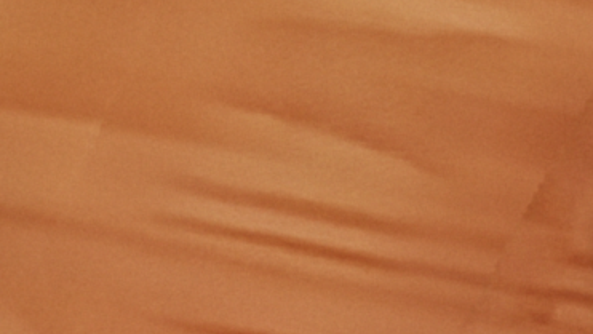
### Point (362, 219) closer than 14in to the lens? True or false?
True

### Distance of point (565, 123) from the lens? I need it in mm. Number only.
203

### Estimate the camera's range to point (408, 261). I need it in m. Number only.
0.207

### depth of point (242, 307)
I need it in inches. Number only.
8.2

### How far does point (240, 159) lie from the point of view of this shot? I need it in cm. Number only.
20.2

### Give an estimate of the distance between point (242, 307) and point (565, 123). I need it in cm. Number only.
8.6

